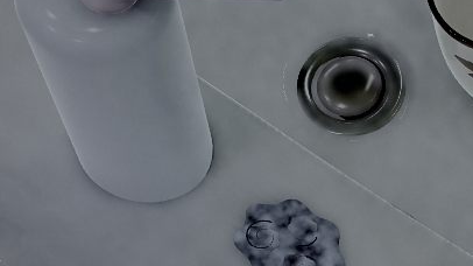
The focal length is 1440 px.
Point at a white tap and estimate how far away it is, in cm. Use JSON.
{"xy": [115, 131], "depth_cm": 48.8}
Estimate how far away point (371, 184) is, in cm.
71.6
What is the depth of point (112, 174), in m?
0.522
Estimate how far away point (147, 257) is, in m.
0.525
